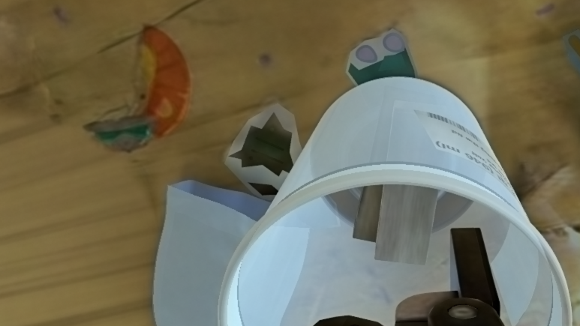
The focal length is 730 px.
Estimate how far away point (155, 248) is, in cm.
38.5
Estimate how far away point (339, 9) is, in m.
0.324
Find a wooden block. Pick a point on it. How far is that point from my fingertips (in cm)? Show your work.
Where the fingertips would meet: pixel (544, 265), depth ≈ 16.9 cm
Wooden block: pixel (416, 218), depth ≈ 33.5 cm
Forward = object depth - fingertip depth = 33.5 - 16.9 = 16.6 cm
Right of the fingertips ≈ -2.2 cm
Down from the fingertips ≈ -0.9 cm
Total distance = √(forward² + right² + down²) = √(16.6² + (-2.2)² + (-0.9)²) = 16.8 cm
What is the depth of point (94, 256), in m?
0.389
